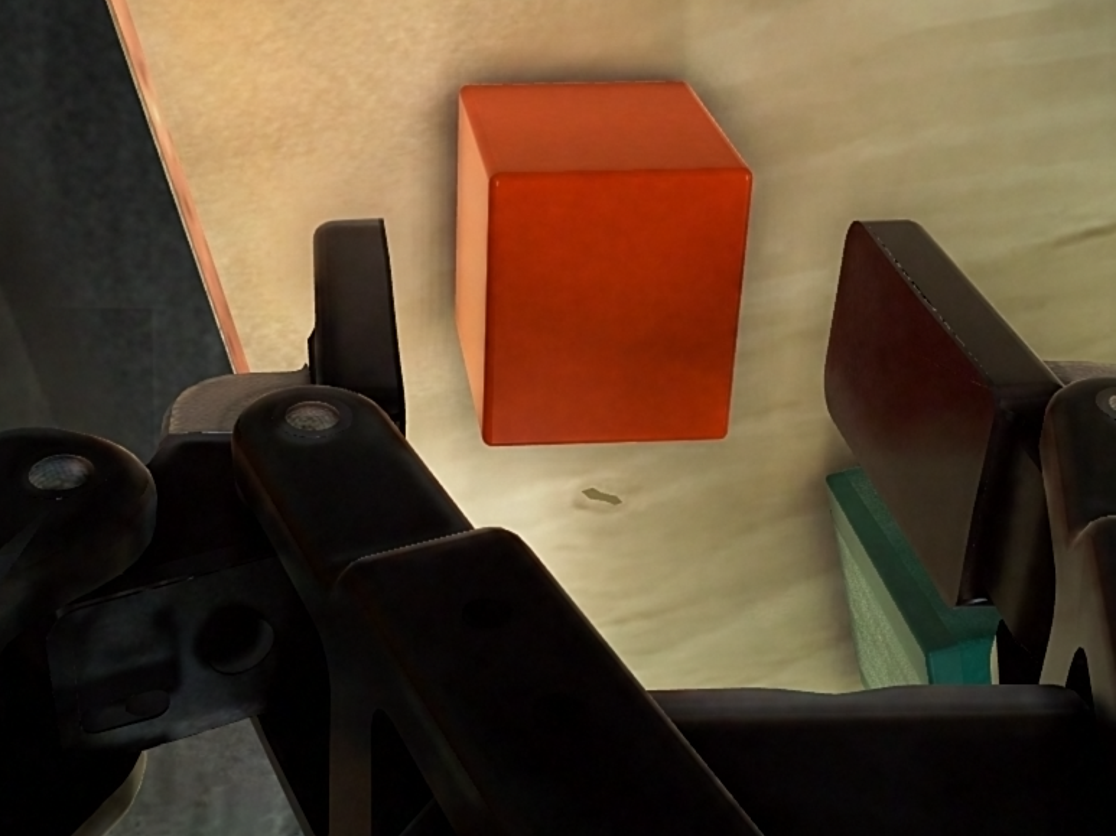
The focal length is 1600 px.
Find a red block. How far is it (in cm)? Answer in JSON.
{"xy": [563, 321], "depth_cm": 17.0}
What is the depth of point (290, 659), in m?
0.119
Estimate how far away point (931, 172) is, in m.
0.200
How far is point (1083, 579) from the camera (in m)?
0.099
